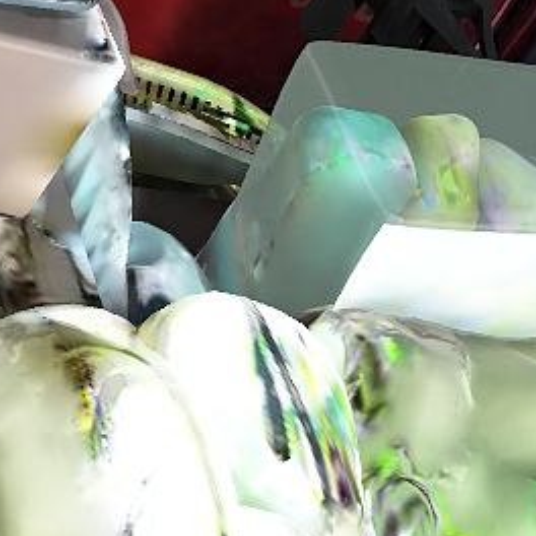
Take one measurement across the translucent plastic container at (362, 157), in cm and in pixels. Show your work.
Actual size ≈ 17.6 cm
Opposite edges: (438, 326), (487, 58)
Size in the image = √((487 − 438)² + (326 − 58)²) = 272 px
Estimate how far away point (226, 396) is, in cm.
101.7
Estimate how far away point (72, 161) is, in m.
1.187
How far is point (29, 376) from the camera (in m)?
0.991
